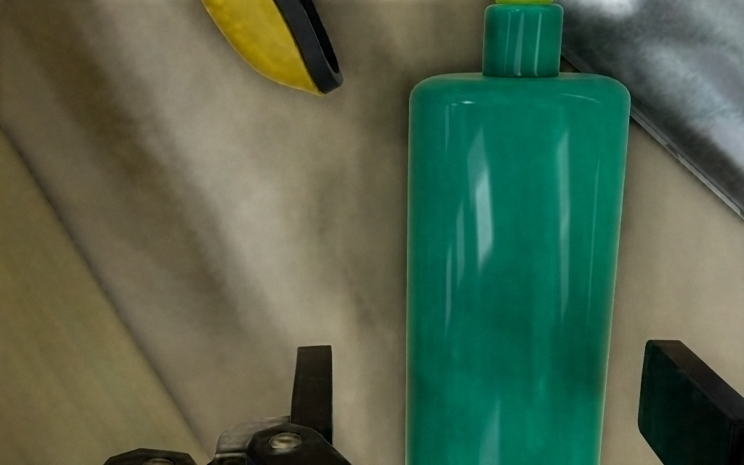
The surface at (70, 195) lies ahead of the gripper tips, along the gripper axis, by 1.1 in.
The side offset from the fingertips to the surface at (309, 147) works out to 1.5 in to the left.
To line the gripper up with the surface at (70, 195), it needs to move 3.7 in to the left.
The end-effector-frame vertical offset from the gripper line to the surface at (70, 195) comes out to 1.4 in up.
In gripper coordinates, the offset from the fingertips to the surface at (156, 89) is 2.8 in to the left, 2.3 in up and 1.1 in forward.
